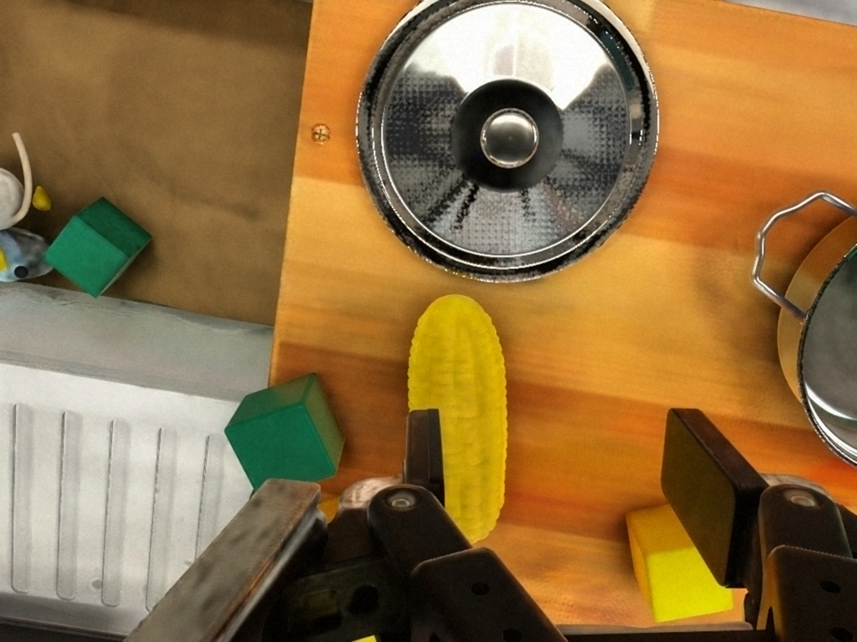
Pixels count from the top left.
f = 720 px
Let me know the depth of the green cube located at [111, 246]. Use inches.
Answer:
Approx. 12.8 inches.
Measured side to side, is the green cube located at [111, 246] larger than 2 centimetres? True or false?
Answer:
True.
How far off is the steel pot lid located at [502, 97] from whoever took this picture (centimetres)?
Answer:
Approx. 23.0 centimetres.
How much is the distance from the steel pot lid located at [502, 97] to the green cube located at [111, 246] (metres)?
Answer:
Approx. 0.195 metres.
